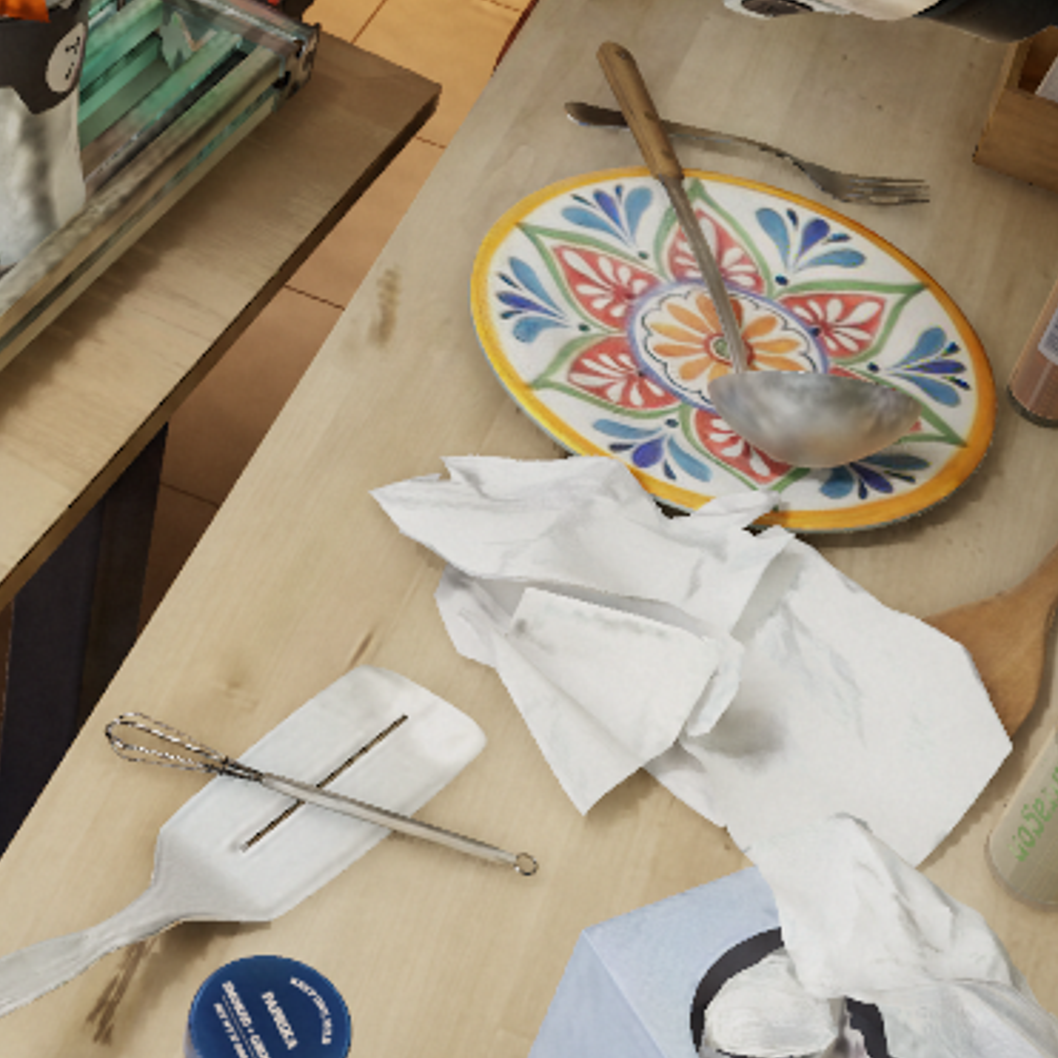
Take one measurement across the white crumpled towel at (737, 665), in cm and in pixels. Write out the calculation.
True size ≈ 24.1 cm
Endpoints: (439, 606), (998, 718)
Size in the image = √((998 - 439)² + (718 - 606)²) = 570 px
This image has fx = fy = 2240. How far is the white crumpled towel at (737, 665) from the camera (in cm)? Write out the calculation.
Distance from the camera = focal length · true size / size in the image = 2240 · 24.1 / 570 = 94.7 cm
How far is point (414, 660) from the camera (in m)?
0.937
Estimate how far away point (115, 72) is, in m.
1.259
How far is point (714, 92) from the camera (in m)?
1.294
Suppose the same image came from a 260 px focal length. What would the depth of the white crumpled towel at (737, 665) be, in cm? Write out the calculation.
Distance from the camera = focal length · true size / size in the image = 260 · 24.1 / 570 = 11.0 cm
